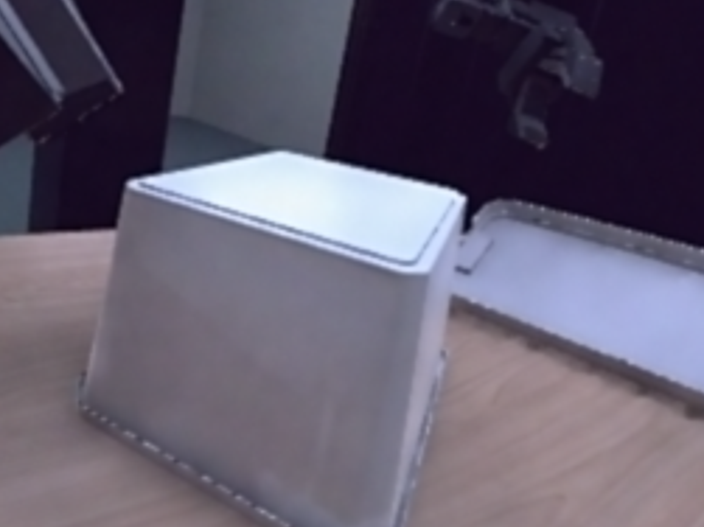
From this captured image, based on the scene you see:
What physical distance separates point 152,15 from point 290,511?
0.603 meters

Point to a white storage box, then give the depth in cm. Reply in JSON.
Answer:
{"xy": [301, 399], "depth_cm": 23.4}

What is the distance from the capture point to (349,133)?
181.9 cm

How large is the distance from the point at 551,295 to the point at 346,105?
135.6cm

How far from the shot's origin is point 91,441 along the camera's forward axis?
255mm

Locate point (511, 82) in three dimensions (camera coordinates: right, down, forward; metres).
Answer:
(0.171, -0.209, 0.635)

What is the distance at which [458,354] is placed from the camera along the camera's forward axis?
461 mm

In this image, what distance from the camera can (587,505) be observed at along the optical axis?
13.21 inches

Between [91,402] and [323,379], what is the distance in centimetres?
13.0

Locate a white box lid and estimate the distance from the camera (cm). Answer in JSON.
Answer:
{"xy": [553, 278], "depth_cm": 58.8}

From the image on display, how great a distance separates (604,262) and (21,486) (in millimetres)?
557

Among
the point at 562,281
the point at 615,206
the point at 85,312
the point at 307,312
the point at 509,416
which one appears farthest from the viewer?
the point at 615,206

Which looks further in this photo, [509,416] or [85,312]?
[509,416]

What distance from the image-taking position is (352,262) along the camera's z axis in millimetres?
217

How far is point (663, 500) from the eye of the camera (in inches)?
14.22

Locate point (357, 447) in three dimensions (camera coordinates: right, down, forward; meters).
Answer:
(-0.002, 0.071, 0.232)

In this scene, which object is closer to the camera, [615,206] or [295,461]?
[295,461]

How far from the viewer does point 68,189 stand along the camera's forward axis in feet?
2.030

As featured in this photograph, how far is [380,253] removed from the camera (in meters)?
0.221
